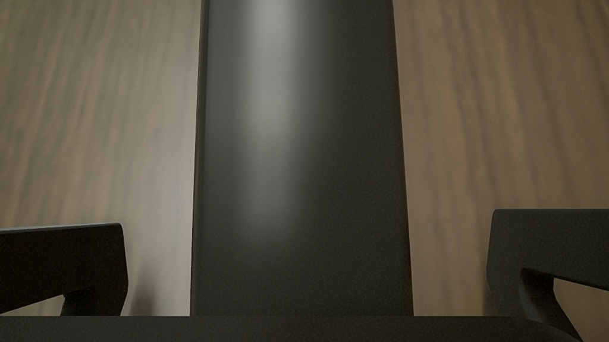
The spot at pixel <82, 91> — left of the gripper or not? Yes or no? yes
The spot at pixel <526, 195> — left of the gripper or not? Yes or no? no
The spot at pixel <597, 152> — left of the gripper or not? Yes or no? no
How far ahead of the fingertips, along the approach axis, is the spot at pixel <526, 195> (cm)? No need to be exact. 2 centimeters forward.
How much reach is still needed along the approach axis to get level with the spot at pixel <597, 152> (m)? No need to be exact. The spot at pixel <597, 152> is 0.03 meters ahead.
